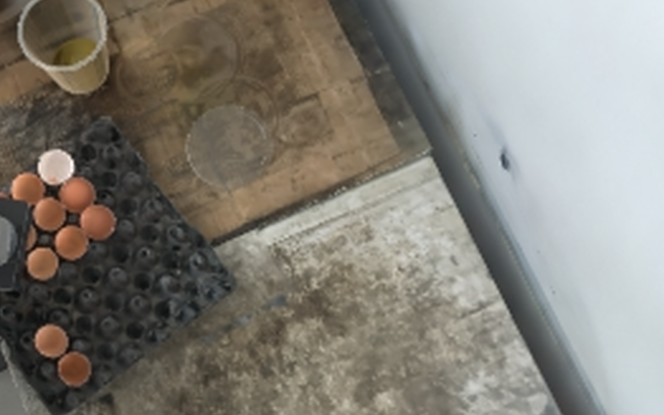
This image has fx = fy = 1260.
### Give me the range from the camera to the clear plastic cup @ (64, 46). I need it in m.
1.66m.

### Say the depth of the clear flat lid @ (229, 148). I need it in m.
1.64m.

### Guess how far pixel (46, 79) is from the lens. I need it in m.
1.65m.

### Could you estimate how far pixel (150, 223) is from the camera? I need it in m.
1.57m.

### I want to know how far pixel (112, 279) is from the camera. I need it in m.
1.53m.

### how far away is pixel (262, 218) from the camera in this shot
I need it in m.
1.63m.

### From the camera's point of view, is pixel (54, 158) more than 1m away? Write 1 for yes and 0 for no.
1

